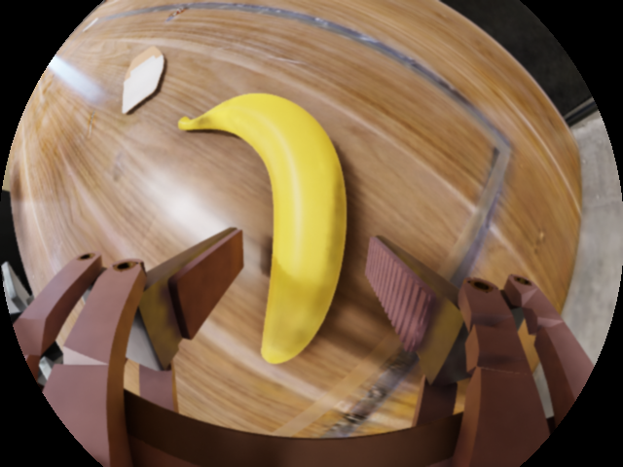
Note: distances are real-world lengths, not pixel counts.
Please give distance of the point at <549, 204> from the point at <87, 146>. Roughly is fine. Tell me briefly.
Roughly 50 cm.
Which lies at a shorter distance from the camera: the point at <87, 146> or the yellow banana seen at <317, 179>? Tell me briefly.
The yellow banana seen at <317, 179>, it seems.
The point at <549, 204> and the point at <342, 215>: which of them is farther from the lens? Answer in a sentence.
The point at <549, 204> is deeper.
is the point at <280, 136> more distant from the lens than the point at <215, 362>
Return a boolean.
False
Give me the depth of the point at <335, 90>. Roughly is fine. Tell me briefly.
13 cm.
